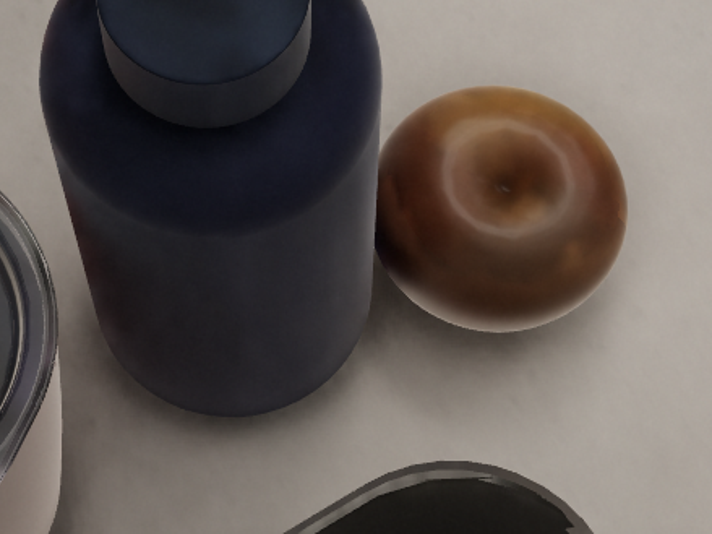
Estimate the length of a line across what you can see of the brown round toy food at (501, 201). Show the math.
Physical size ≈ 6.3 cm
Edges: (495, 332), (508, 86)
Size in pixels = √((508 - 495)² + (332 - 86)²) = 246 px
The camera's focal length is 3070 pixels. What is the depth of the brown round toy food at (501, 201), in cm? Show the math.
Depth = focal length × physical size / size in pixels = 3070 × 6.3 / 246 = 78.6 cm
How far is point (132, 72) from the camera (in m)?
0.608
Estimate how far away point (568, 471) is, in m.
0.805
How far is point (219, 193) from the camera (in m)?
0.632
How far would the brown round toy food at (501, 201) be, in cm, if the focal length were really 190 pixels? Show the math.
Depth = focal length × physical size / size in pixels = 190 × 6.3 / 246 = 4.9 cm
